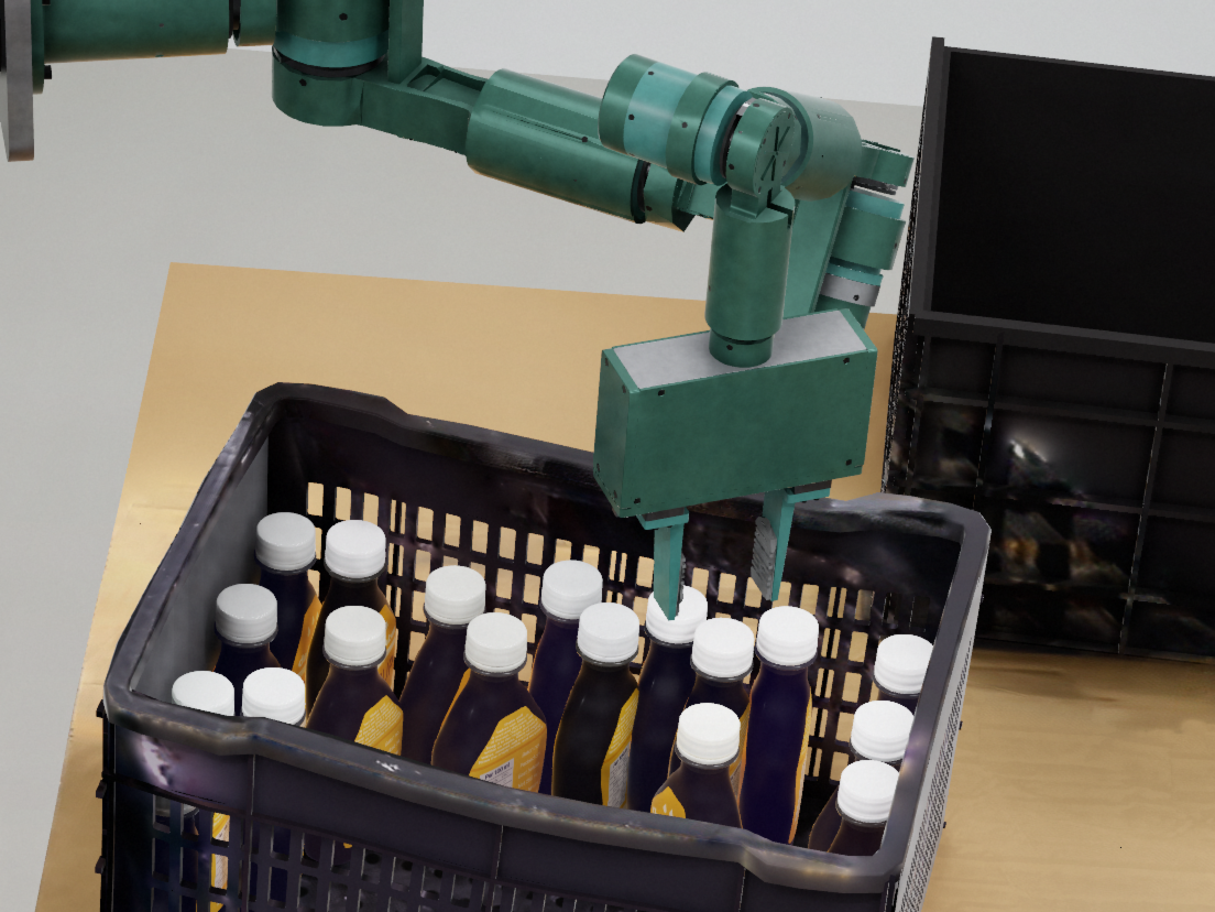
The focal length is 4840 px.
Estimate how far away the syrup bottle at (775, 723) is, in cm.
304.5
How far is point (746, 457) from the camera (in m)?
2.725
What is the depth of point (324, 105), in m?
2.966
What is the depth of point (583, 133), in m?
2.909
